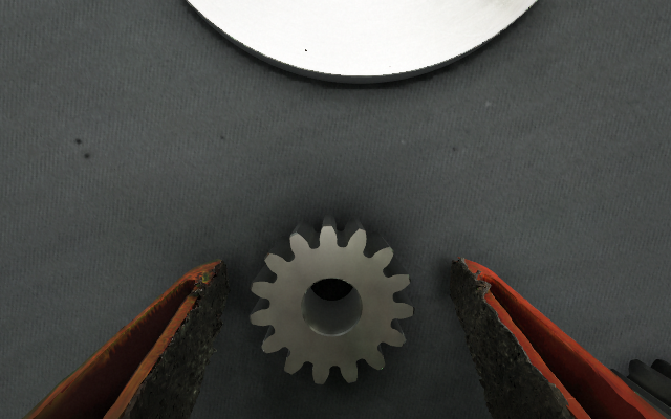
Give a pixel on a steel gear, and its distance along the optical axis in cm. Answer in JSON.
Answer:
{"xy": [353, 328], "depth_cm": 9.0}

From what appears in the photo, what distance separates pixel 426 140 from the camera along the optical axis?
0.111 m

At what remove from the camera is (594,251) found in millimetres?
115

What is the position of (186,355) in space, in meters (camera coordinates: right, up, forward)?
(-0.030, -0.029, 0.070)

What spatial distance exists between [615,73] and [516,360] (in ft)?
0.323

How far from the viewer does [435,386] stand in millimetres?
119

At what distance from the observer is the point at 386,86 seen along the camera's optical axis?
10.9cm

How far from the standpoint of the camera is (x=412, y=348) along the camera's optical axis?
0.117 meters

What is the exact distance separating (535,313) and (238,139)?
92 mm

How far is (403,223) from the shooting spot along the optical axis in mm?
113

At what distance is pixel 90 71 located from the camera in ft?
0.353

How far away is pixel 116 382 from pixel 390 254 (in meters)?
0.063

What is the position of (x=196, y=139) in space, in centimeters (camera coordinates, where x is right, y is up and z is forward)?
(-4.3, 2.2, 11.0)

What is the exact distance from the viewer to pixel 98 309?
0.378 ft

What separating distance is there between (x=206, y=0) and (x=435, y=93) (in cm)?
7.2
